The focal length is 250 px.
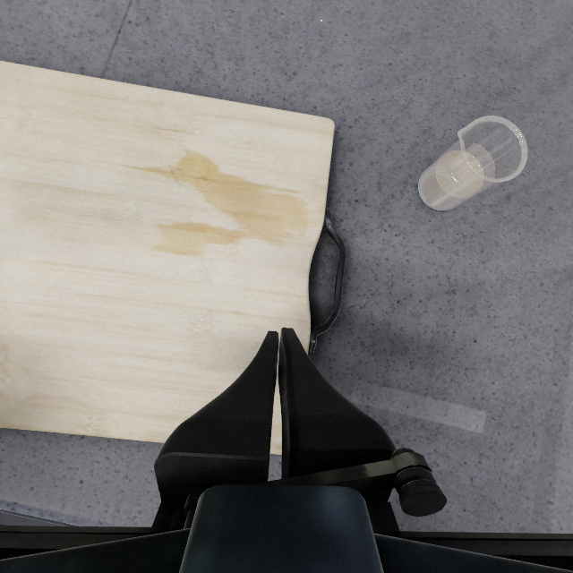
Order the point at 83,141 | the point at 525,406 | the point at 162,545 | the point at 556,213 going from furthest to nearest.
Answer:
the point at 556,213
the point at 525,406
the point at 83,141
the point at 162,545

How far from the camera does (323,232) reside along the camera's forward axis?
22.3 centimetres

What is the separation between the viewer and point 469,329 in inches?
8.78

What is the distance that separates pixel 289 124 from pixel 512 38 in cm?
26.1

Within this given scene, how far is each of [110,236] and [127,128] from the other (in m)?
0.090

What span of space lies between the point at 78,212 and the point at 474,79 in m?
0.382

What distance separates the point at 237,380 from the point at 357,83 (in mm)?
289

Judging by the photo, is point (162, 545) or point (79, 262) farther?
point (79, 262)

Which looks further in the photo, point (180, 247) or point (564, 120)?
point (564, 120)

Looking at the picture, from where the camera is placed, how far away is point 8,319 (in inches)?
7.14

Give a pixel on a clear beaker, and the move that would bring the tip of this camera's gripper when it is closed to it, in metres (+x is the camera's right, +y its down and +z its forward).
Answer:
(501, 149), offset (0.166, -0.132, 0.063)

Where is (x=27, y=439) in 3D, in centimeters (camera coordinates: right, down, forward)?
(-19.8, 11.7, 19.2)

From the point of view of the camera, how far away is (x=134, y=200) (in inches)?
7.73

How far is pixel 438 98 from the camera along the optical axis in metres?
0.245

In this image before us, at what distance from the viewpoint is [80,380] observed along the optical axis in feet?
0.591

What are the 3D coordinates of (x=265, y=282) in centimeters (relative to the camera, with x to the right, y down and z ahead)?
(-1.6, -0.3, 19.6)

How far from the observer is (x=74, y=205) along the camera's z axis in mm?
193

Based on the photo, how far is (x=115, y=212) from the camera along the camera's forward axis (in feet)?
0.638
